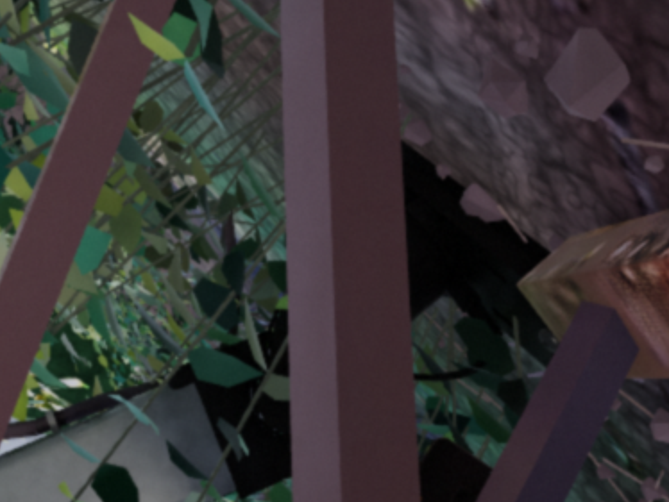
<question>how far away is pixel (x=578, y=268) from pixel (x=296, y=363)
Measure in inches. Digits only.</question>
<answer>9</answer>
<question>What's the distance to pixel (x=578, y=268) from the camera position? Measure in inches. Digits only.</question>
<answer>13</answer>
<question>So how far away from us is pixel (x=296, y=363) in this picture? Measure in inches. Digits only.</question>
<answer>5</answer>
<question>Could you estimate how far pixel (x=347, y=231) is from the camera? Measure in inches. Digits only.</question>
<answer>4</answer>
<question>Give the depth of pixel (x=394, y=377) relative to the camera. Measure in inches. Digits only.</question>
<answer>5</answer>
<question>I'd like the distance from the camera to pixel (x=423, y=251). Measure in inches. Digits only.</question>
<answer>17</answer>
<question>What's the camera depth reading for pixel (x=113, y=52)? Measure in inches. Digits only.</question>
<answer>11</answer>
